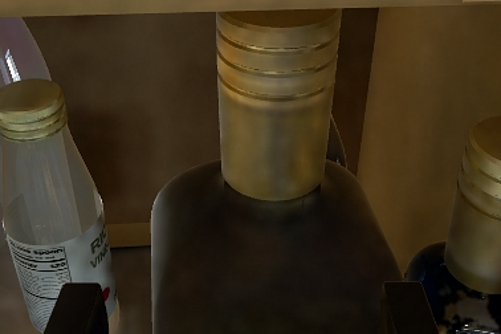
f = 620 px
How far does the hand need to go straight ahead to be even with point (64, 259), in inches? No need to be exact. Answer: 7 in
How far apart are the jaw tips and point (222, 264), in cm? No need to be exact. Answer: 4 cm
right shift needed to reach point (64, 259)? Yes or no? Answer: no
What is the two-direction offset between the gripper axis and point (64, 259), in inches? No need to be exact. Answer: left by 4 in, down by 5 in
